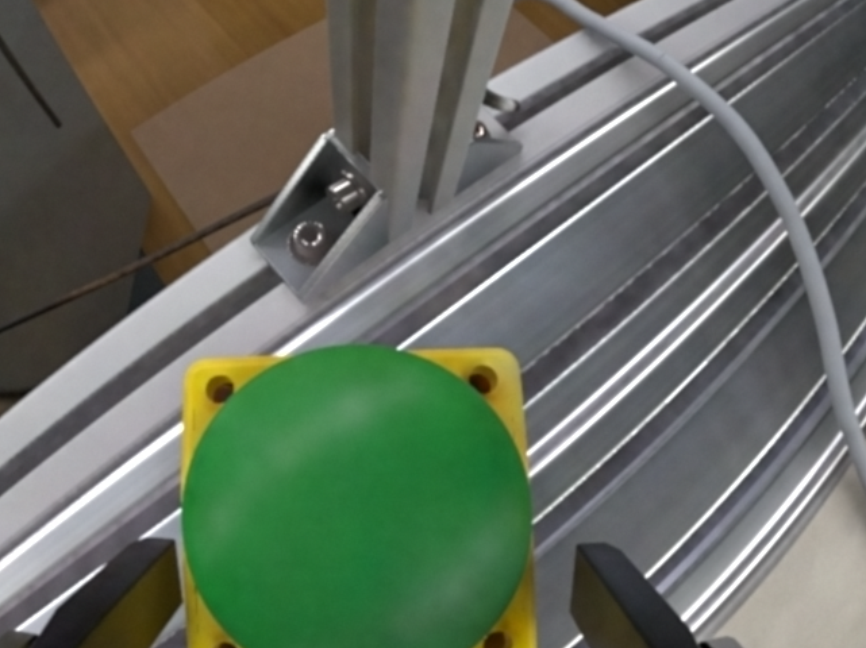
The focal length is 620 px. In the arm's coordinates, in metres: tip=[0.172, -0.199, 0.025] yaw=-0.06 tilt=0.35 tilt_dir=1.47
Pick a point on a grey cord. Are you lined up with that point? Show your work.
Grey cord: at (831, 334)
Where the gripper would land: (372, 568)
Error right in the image ≈ 0.158 m
Error up in the image ≈ 0.065 m
Image right, in the arm's axes = (cos(yaw), sin(yaw)) = (cos(-0.06), sin(-0.06)) = (0.998, -0.060)
Image up, in the arm's axes = (-sin(yaw), cos(yaw)) = (0.060, 0.998)
Move = error right × image right + error up × image up = 0.158 × (0.998, -0.060) + 0.065 × (0.060, 0.998) = (0.162, 0.055) m
New position = tip + move = (0.172, -0.199) + (0.162, 0.055) = (0.334, -0.144) m
Length of the move = √(0.162² + 0.055²) = 0.171 m
Lined up (within 0.02 m)? 0.171 ≥ 0.02, so no
